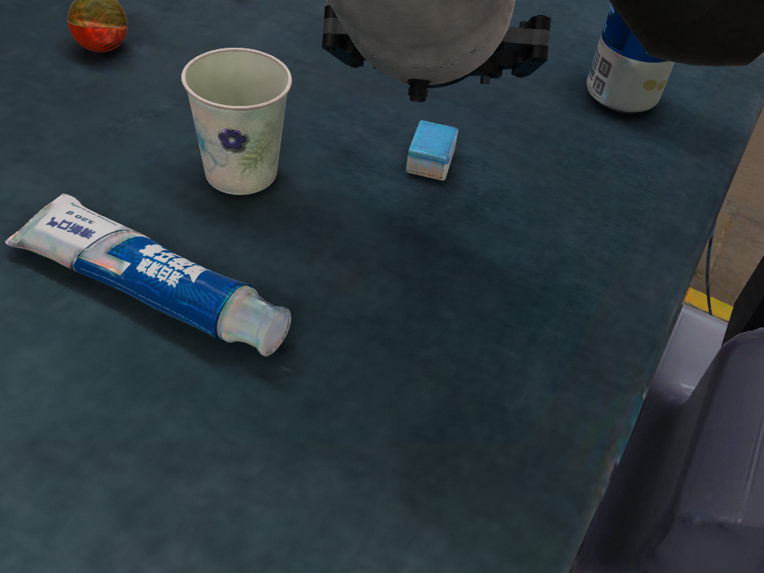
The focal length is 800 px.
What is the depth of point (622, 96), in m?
0.68
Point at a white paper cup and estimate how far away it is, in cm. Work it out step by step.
Position in the image: (251, 111)
Endpoints: (228, 47), (264, 188)
Span in the image = sqrt((264 - 228)^2 + (188 - 47)^2) = 146 px
True span: about 10.1 cm
Distance = focal length * true span / span in the image = 800 * 10.1 / 146 = 55.3 cm
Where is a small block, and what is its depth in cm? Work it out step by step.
Position in the image: (434, 138)
Endpoints: (410, 145), (452, 154)
Span in the image = sqrt((452 - 410)^2 + (154 - 145)^2) = 43 px
True span: about 3.3 cm
Distance = focal length * true span / span in the image = 800 * 3.3 / 43 = 61.4 cm
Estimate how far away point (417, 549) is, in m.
0.41
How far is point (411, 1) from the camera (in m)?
0.27
